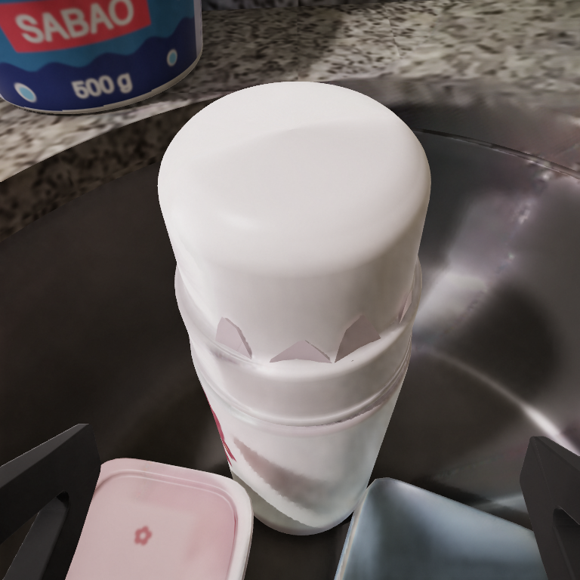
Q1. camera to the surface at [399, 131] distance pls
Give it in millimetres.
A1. 97 mm

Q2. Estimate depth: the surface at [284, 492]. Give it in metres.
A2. 0.173 m

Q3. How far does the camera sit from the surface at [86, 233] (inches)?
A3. 8.0 in

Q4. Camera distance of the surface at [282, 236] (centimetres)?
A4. 8.2 cm

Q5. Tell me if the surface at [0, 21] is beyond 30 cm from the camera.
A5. no

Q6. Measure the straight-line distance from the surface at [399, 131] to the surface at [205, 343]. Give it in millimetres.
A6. 63 mm

